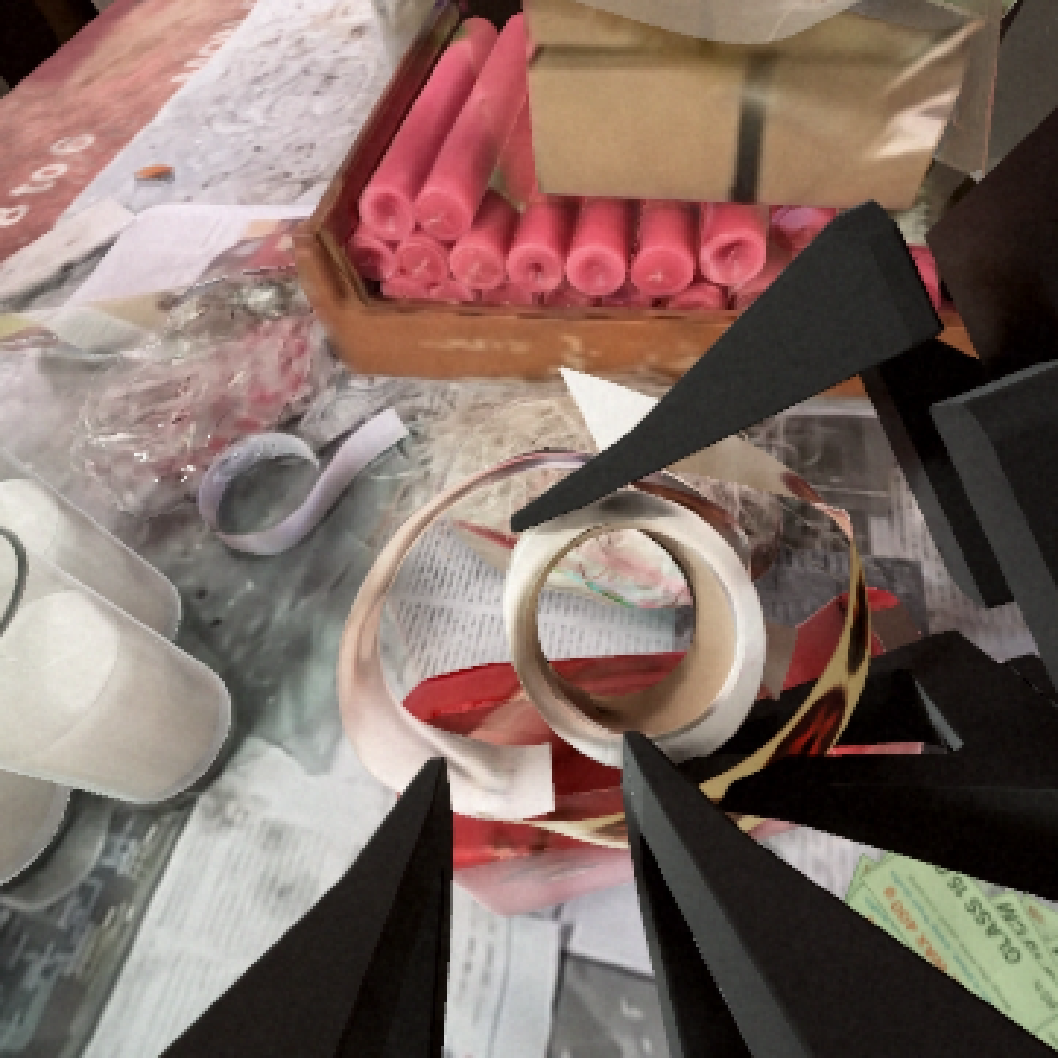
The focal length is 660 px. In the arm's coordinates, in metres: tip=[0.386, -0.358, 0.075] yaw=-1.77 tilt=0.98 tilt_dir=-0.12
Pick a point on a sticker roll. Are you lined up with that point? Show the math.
Sticker roll: at (723, 609)
Spot straight below the gripper: (587, 858)
Gap right in the picture: about 0.040 m
Gap up in the picture: about 0.034 m
Picture right, in the arm's axes = (cos(yaw), sin(yaw)) = (cos(-1.77), sin(-1.77)) = (-0.198, -0.980)
Picture up, in the arm's axes = (-sin(yaw), cos(yaw)) = (0.980, -0.198)
Move = gap right * picture right + gap up * picture up = 0.040 * (-0.198, -0.980) + 0.034 * (0.980, -0.198) = (0.025, -0.046) m
Goal = tip + move = (0.386, -0.358) + (0.025, -0.046) = (0.411, -0.404) m
Distance to move = sqrt(0.025^2 + (-0.046)^2) = 0.052 m
Lined up (within 0.02 m)? 0.052 >= 0.02, so no
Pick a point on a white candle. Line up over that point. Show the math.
White candle: at (103, 679)
Spot straight below the gripper: (587, 858)
Gap right in the picture: about -0.186 m
Gap up in the picture: about 0.073 m
Picture right, in the arm's axes = (cos(yaw), sin(yaw)) = (cos(-1.77), sin(-1.77)) = (-0.198, -0.980)
Picture up, in the arm's axes = (-sin(yaw), cos(yaw)) = (0.980, -0.198)
Move = gap right * picture right + gap up * picture up = -0.186 * (-0.198, -0.980) + 0.073 * (0.980, -0.198) = (0.108, 0.168) m
Goal = tip + move = (0.386, -0.358) + (0.108, 0.168) = (0.494, -0.190) m
Distance to move = sqrt(0.108^2 + 0.168^2) = 0.200 m
Already lined up (within 0.02 m)? 0.200 >= 0.02, so no
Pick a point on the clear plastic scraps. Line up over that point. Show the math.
Clear plastic scraps: at (188, 407)
Spot straight below the gripper: (587, 858)
Gap right in the picture: about -0.238 m
Gap up in the picture: about 0.286 m
Picture right, in the arm's axes = (cos(yaw), sin(yaw)) = (cos(-1.77), sin(-1.77)) = (-0.198, -0.980)
Picture up, in the arm's axes = (-sin(yaw), cos(yaw)) = (0.980, -0.198)
Move = gap right * picture right + gap up * picture up = -0.238 * (-0.198, -0.980) + 0.286 * (0.980, -0.198) = (0.327, 0.177) m
Goal = tip + move = (0.386, -0.358) + (0.327, 0.177) = (0.713, -0.181) m
Distance to move = sqrt(0.327^2 + 0.177^2) = 0.372 m
Already lined up (within 0.02 m)? 0.372 >= 0.02, so no
